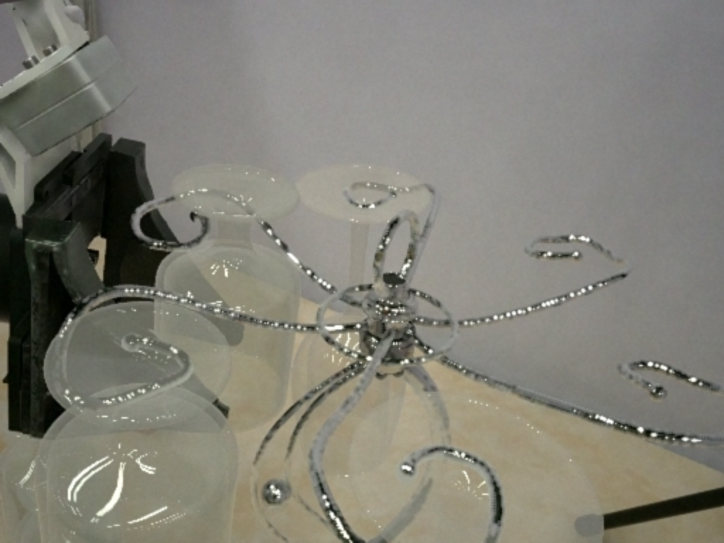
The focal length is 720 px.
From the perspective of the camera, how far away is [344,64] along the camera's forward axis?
760 millimetres

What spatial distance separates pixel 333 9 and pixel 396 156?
164 mm

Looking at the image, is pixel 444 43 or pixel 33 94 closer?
pixel 33 94

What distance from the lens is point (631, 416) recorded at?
0.762 m

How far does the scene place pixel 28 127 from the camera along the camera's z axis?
272 millimetres

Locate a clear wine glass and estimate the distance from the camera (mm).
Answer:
(362, 188), 380 mm

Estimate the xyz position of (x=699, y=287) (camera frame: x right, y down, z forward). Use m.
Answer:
(0.316, 0.015, 0.674)

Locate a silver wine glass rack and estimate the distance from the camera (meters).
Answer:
[382, 324], 0.280 meters

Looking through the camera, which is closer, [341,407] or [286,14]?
[341,407]

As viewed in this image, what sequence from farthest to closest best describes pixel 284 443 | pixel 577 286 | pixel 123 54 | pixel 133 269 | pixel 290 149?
1. pixel 123 54
2. pixel 290 149
3. pixel 577 286
4. pixel 284 443
5. pixel 133 269

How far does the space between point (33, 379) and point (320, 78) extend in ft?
1.827

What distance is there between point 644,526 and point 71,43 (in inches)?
23.82

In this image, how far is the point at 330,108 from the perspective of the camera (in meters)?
0.790

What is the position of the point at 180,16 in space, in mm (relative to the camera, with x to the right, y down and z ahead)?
(-212, -298, 839)

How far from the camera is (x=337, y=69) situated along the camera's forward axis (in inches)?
30.19

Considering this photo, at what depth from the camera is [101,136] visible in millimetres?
358

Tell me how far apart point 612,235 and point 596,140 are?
9.4cm

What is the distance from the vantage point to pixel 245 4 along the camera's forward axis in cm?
79.0

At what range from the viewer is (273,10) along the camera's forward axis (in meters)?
0.776
